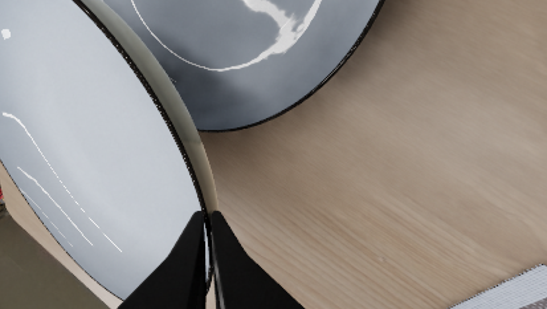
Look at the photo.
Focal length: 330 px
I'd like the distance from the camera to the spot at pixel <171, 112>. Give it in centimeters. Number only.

9.3

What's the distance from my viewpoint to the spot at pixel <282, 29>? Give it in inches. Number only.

6.3

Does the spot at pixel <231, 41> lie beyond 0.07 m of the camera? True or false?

True

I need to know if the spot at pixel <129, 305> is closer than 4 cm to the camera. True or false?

False

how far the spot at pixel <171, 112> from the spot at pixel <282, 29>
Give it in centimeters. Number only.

8.9

